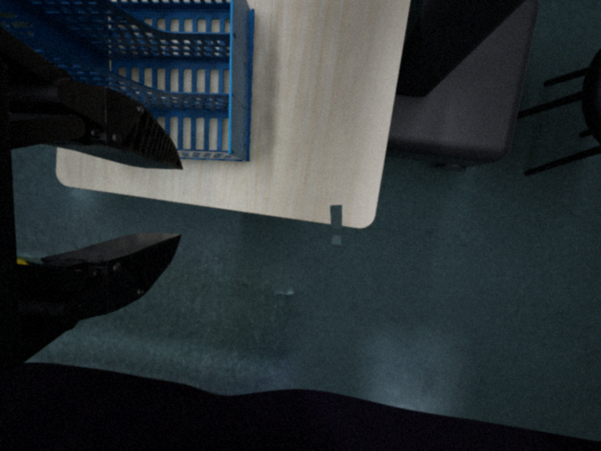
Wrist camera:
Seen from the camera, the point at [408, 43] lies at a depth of 0.595 metres.
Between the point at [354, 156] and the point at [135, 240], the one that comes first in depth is the point at [135, 240].
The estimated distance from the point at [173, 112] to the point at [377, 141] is 0.363 metres.
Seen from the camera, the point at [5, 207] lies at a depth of 0.064 metres.
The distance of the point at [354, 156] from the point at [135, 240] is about 0.411 metres.
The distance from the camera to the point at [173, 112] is 0.507 metres.
